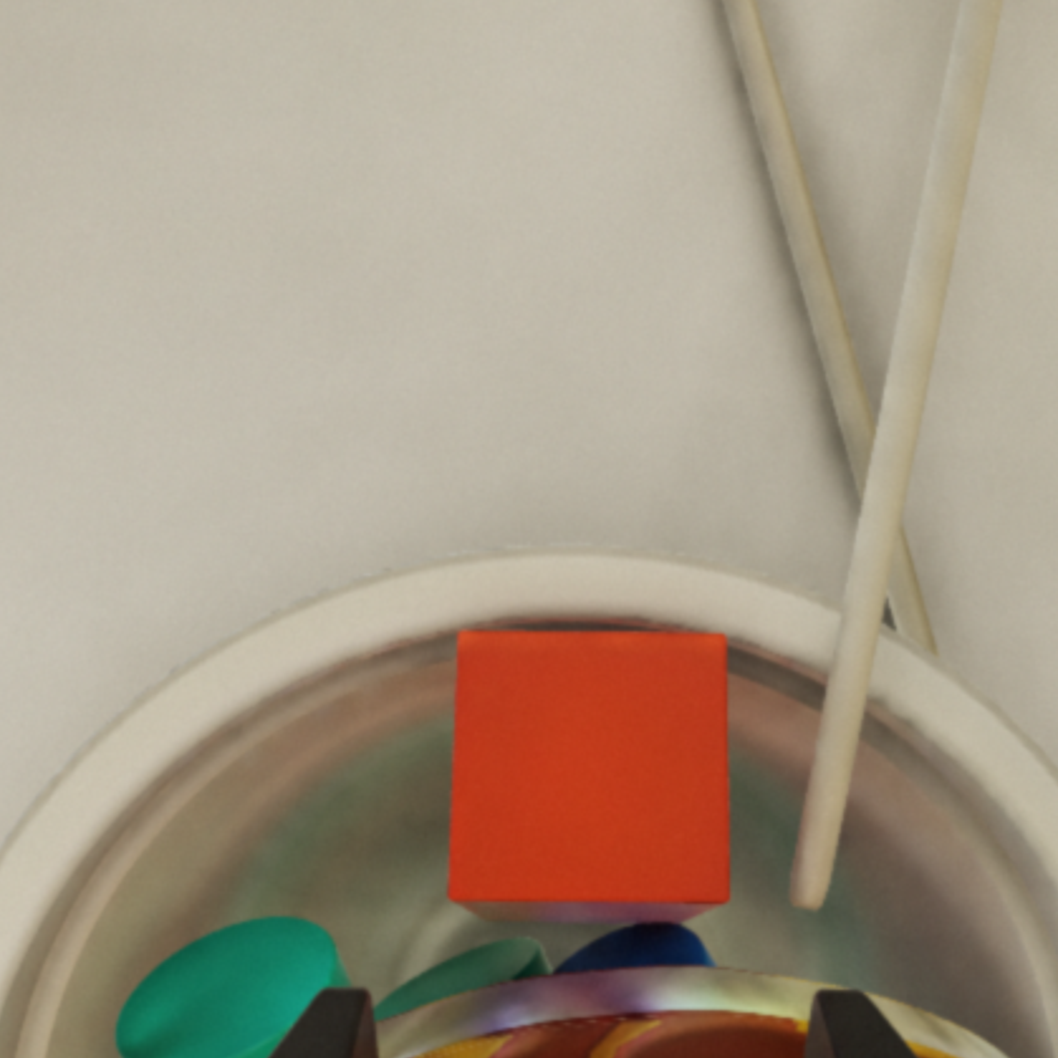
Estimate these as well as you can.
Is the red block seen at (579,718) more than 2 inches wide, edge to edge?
nope
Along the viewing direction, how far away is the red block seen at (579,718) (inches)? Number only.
5.2
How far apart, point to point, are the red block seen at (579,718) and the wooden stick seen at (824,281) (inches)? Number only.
3.8
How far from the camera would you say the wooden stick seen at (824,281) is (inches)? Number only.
7.6
